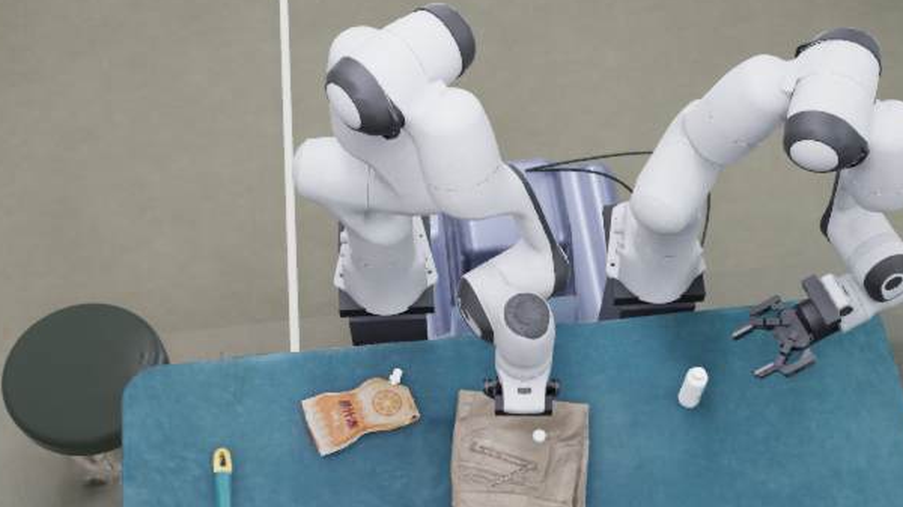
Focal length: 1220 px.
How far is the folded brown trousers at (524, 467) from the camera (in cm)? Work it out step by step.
Physical span ≈ 23.3 cm
Opposite edges: (451, 459), (586, 475)
Span in the image = √((586 − 451)² + (475 − 459)²) = 136 px
Distance = focal length × physical span / span in the image = 1220 × 23.3 / 136 = 209.0 cm
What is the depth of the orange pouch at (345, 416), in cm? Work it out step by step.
Physical span ≈ 18.1 cm
Opposite edges: (310, 429), (409, 393)
Span in the image = √((409 − 310)² + (429 − 393)²) = 105 px
Distance = focal length × physical span / span in the image = 1220 × 18.1 / 105 = 210.3 cm
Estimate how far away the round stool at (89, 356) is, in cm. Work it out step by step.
Physical span ≈ 31.4 cm
Opposite edges: (50, 450), (111, 304)
Span in the image = √((111 − 50)² + (450 − 304)²) = 158 px
Distance = focal length × physical span / span in the image = 1220 × 31.4 / 158 = 242.5 cm
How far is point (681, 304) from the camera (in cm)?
227.6
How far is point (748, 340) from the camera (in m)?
2.250
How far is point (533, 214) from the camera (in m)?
1.776
